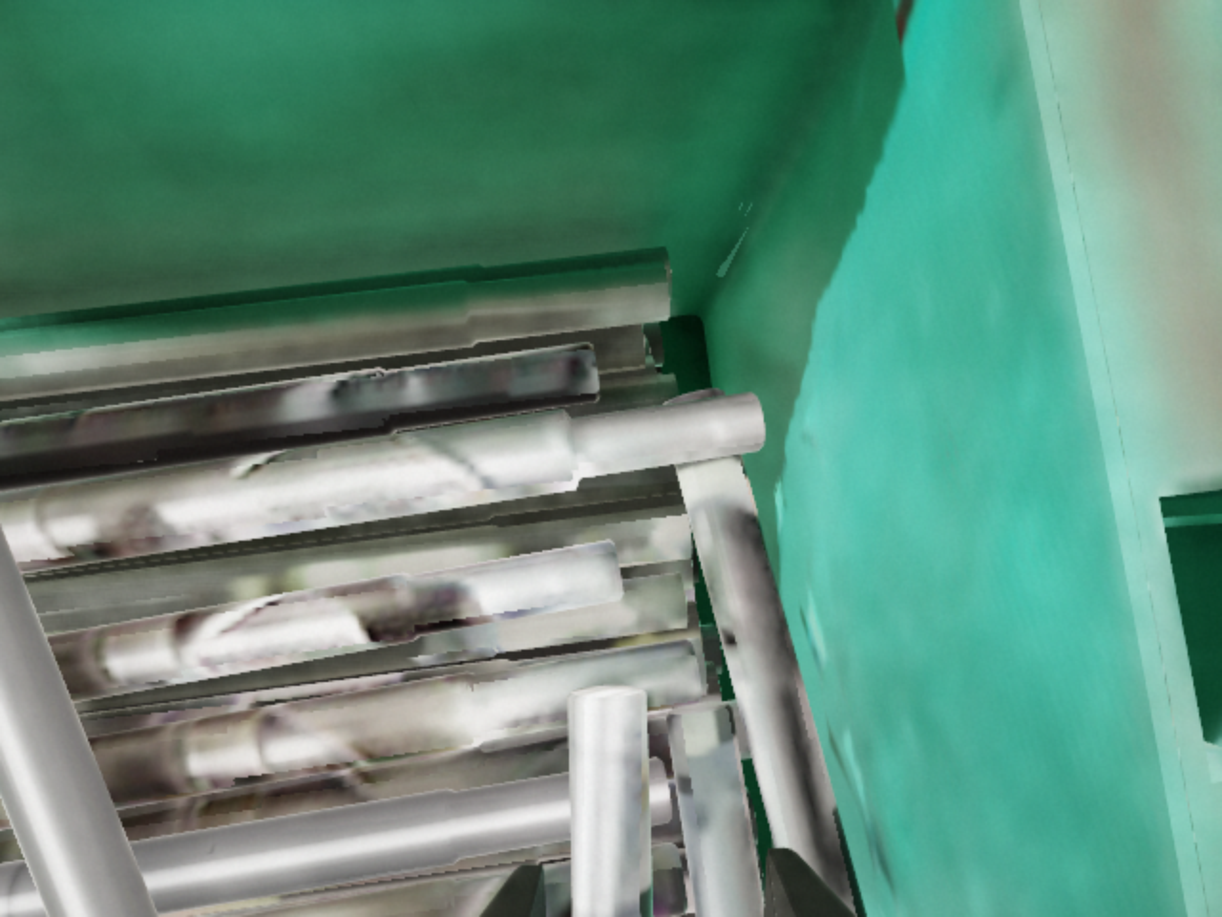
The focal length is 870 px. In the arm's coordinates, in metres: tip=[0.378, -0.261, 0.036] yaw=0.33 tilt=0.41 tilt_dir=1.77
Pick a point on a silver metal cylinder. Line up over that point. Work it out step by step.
Silver metal cylinder: at (608, 877)
Where the gripper would land: (646, 864)
Error right in the image ≈ -0.006 m
Error up in the image ≈ -0.001 m
Image right, in the arm's axes = (cos(yaw), sin(yaw)) = (cos(0.33), sin(0.33)) = (0.946, 0.324)
Image up, in the arm's axes = (-sin(yaw), cos(yaw)) = (-0.324, 0.946)
Move = error right * image right + error up * image up = -0.006 * (0.946, 0.324) + (-0.001) * (-0.324, 0.946) = (-0.005, -0.003) m
Goal = tip + move = (0.378, -0.261) + (-0.005, -0.003) = (0.373, -0.264) m
Length of the move = sqrt((-0.005)^2 + (-0.003)^2) = 0.006 m
Lined up before the move (within 0.02 m)? 0.006 < 0.02, so yes
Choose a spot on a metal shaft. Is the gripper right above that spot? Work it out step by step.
Metal shaft: at (245, 633)
Where the gripper would land: (646, 864)
Error right in the image ≈ -0.060 m
Error up in the image ≈ 0.029 m
Image right, in the arm's axes = (cos(yaw), sin(yaw)) = (cos(0.33), sin(0.33)) = (0.946, 0.324)
Image up, in the arm's axes = (-sin(yaw), cos(yaw)) = (-0.324, 0.946)
Move = error right * image right + error up * image up = -0.060 * (0.946, 0.324) + 0.029 * (-0.324, 0.946) = (-0.066, 0.008) m
Goal = tip + move = (0.378, -0.261) + (-0.066, 0.008) = (0.312, -0.253) m
Length of the move = sqrt((-0.066)^2 + 0.008^2) = 0.066 m
Lined up (within 0.02 m)? 0.066 >= 0.02, so no
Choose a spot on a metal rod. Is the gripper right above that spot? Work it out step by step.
Metal rod: at (797, 753)
Where the gripper would land: (646, 864)
Error right in the image ≈ 0.024 m
Error up in the image ≈ 0.011 m
Image right, in the arm's axes = (cos(yaw), sin(yaw)) = (cos(0.33), sin(0.33)) = (0.946, 0.324)
Image up, in the arm's axes = (-sin(yaw), cos(yaw)) = (-0.324, 0.946)
Move = error right * image right + error up * image up = 0.024 * (0.946, 0.324) + 0.011 * (-0.324, 0.946) = (0.019, 0.018) m
Goal = tip + move = (0.378, -0.261) + (0.019, 0.018) = (0.397, -0.243) m
Length of the move = sqrt(0.019^2 + 0.018^2) = 0.026 m
Lined up (within 0.02 m)? 0.026 >= 0.02, so no
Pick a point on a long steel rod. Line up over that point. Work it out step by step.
Long steel rod: at (174, 883)
Where the gripper would land: (646, 864)
Error right in the image ≈ -0.068 m
Error up in the image ≈ -0.006 m
Image right, in the arm's axes = (cos(yaw), sin(yaw)) = (cos(0.33), sin(0.33)) = (0.946, 0.324)
Image up, in the arm's axes = (-sin(yaw), cos(yaw)) = (-0.324, 0.946)
Move = error right * image right + error up * image up = -0.068 * (0.946, 0.324) + (-0.006) * (-0.324, 0.946) = (-0.062, -0.028) m
Goal = tip + move = (0.378, -0.261) + (-0.062, -0.028) = (0.316, -0.289) m
Length of the move = sqrt((-0.062)^2 + (-0.028)^2) = 0.068 m
Lined up before the move (within 0.02 m)? 0.068 >= 0.02, so no
